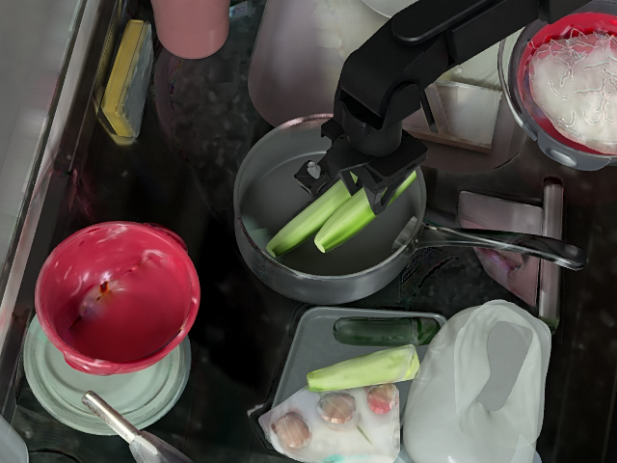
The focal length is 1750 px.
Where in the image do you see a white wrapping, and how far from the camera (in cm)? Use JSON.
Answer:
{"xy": [366, 425], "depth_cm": 194.2}

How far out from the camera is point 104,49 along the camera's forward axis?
208.9 centimetres

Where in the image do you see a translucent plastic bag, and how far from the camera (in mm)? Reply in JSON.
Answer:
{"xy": [465, 420], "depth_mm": 1841}

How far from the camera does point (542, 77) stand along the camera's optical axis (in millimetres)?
2085

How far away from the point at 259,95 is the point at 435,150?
0.788 feet

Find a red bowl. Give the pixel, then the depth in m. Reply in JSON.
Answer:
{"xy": [112, 295], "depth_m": 1.952}

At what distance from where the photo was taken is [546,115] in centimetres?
209.4

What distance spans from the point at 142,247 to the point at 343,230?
22.0cm

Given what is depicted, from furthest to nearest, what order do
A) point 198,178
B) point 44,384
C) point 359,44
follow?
1. point 359,44
2. point 198,178
3. point 44,384

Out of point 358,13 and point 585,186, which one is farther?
point 358,13

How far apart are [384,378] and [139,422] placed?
278mm

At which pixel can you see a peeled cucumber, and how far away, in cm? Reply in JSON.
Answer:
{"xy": [352, 370], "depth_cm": 196.0}

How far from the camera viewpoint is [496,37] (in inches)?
71.24

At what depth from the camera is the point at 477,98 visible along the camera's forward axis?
2296mm

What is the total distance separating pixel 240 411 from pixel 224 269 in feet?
0.573

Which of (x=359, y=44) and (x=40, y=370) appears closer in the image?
(x=40, y=370)

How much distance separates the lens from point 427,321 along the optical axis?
1979 mm

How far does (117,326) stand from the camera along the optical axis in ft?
6.354

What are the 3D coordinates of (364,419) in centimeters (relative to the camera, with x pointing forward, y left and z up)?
(194.7, -6.3, -20.8)

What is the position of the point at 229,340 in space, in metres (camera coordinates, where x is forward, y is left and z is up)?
(1.997, 0.090, -0.125)

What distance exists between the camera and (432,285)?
2.033 metres
